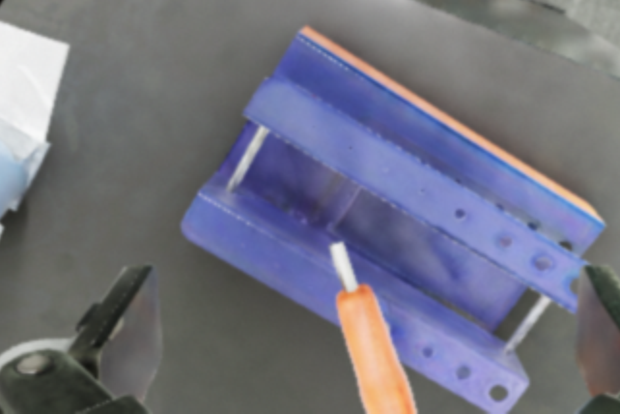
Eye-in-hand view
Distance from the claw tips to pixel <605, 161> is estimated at 31 cm.
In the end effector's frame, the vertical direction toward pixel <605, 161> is down.
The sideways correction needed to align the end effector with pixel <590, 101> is 12 cm right.
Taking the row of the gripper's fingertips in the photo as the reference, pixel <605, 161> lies above it.
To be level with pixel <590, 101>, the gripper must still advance 28 cm.
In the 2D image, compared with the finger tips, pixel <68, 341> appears lower.
